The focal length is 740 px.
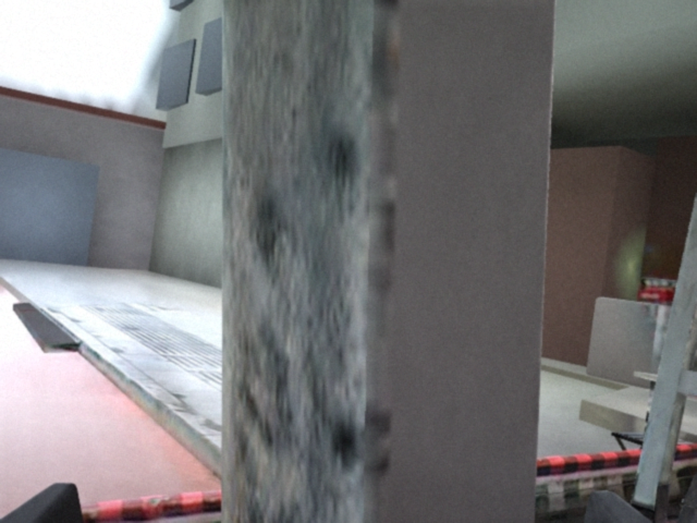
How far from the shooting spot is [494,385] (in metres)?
0.09

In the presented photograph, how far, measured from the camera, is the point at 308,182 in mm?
78

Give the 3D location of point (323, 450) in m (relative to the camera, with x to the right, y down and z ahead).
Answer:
(-0.003, 0.020, 0.077)

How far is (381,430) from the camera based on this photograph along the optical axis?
0.242 feet

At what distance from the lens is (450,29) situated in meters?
0.07

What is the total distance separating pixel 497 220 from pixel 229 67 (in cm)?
3.6

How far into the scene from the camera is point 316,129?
0.250 feet

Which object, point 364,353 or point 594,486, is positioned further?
point 594,486

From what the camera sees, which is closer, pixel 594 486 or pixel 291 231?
pixel 291 231

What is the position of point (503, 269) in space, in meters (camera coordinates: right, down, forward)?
(0.017, 0.001, 0.084)

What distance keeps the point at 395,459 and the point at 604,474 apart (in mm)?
1190

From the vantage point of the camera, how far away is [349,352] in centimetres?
7.4

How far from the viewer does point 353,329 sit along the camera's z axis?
0.239 feet

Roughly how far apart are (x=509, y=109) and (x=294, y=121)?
24 mm

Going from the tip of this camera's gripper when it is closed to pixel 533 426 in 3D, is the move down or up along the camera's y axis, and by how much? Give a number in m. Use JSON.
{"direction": "up", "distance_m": 0.017}

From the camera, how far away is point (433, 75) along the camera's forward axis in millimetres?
74

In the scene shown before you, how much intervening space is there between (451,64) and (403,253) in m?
0.02

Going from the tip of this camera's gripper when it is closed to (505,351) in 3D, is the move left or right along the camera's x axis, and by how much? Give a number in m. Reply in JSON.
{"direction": "right", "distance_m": 0.020}

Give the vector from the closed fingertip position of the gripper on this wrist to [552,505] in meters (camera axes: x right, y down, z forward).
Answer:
(0.316, 0.337, 1.036)

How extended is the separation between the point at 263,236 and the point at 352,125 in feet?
0.06

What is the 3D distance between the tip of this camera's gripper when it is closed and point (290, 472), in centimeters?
2.7

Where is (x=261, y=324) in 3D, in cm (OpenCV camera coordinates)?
(-1.0, 0.7, 8.6)

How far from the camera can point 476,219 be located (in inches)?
3.16

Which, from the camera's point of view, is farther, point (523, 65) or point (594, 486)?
point (594, 486)
